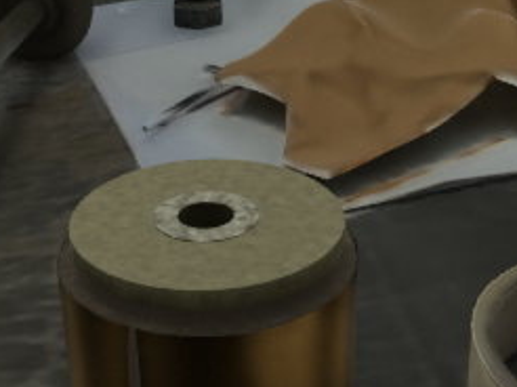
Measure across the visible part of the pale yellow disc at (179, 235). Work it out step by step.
Physical size: about 6.6 cm
Endpoints: (67, 243), (346, 225)
Size in the image = sqrt((346 - 67)^2 + (243 - 225)^2) = 280 px
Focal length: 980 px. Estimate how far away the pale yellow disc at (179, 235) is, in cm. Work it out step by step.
Depth = focal length * physical size / size in the image = 980 * 6.6 / 280 = 23.1 cm
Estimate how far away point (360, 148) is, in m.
0.408
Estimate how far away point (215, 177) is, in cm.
25.8
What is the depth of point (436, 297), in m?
0.331
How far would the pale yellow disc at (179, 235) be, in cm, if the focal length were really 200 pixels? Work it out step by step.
Depth = focal length * physical size / size in the image = 200 * 6.6 / 280 = 4.7 cm
